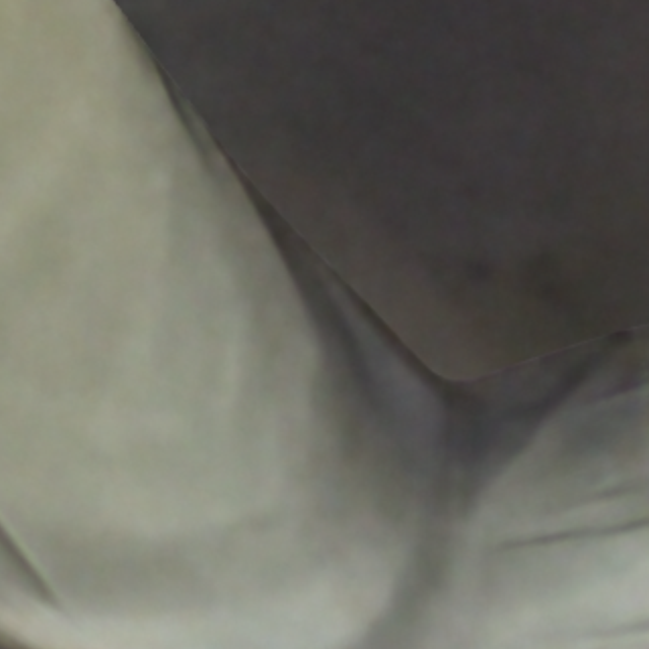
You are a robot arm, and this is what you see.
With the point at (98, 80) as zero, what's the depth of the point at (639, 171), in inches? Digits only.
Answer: 6.3
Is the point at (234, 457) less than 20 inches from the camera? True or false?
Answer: False.
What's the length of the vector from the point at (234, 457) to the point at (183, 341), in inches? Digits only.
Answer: 2.4
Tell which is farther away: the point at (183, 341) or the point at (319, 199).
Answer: point at (319, 199)
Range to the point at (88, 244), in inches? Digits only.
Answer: 26.7
